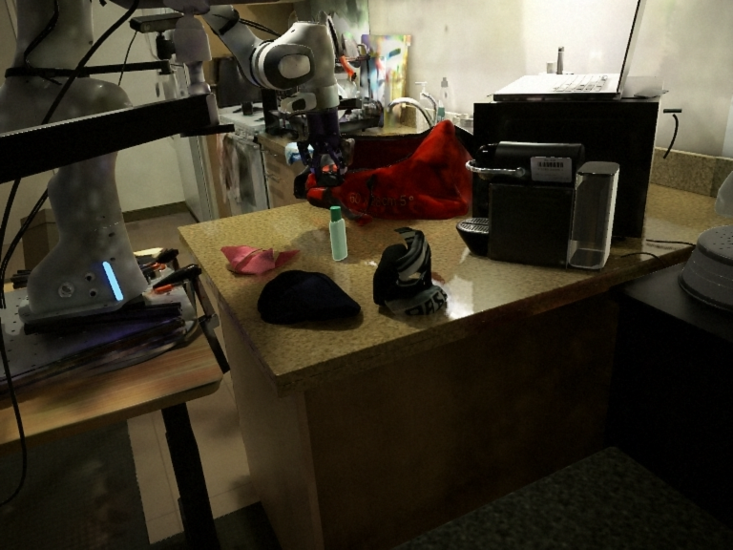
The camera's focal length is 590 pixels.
For this image, determine the depth of the surface at (x=361, y=427).
=> about 4.3 feet
If I drew a straight line from the dark cloth at (x=295, y=304) to the black coffee machine at (x=556, y=206), how long would it be?
=> about 1.7 feet
Quick one: the dark cloth at (x=295, y=304) nearer the lens than the pink cloth at (x=237, y=257)?
=> yep
Is the surface at (x=434, y=523) less than 7.4 feet from the camera?
=> yep
Compare the depth of the silver laptop at (x=517, y=91) and the black striped cloth at (x=400, y=290); which is closer to the camera?
=> the black striped cloth
ok so the surface at (x=300, y=407) and the surface at (x=149, y=428), which one is further away from the camera in this shot
=> the surface at (x=149, y=428)
